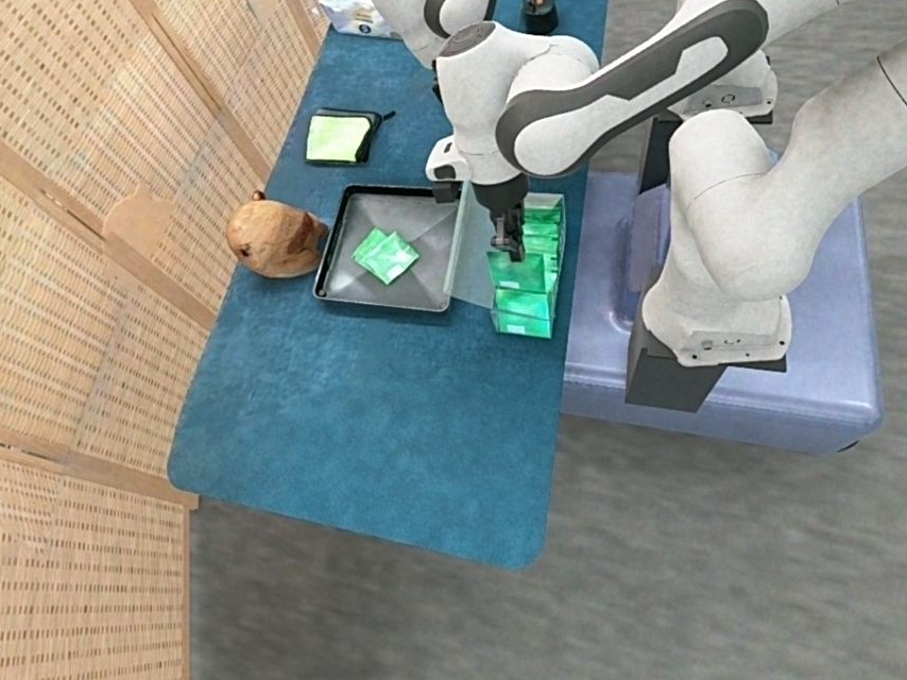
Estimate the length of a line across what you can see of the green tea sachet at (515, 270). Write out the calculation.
Physical span: about 8.4 cm
Edges: (489, 270), (544, 272)
Span in pixels = sqrt((544 - 489)^2 + (272 - 270)^2) = 55 px
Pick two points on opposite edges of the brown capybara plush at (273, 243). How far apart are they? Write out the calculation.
Physical span: about 14.9 cm
Edges: (260, 274), (290, 207)
Span in pixels = sqrt((290 - 260)^2 + (274 - 207)^2) = 73 px
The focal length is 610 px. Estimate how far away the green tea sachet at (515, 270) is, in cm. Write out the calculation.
Distance = focal length * physical span / span in pixels = 610 * 8.4 / 55 = 93.2 cm
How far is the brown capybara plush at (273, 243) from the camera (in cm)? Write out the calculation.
Distance = focal length * physical span / span in pixels = 610 * 14.9 / 73 = 124.5 cm
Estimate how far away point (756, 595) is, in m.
1.428
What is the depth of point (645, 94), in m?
0.565
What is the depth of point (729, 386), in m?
1.282
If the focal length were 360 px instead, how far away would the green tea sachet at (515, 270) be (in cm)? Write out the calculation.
Distance = focal length * physical span / span in pixels = 360 * 8.4 / 55 = 55.0 cm
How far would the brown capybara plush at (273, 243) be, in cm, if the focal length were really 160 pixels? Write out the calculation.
Distance = focal length * physical span / span in pixels = 160 * 14.9 / 73 = 32.7 cm
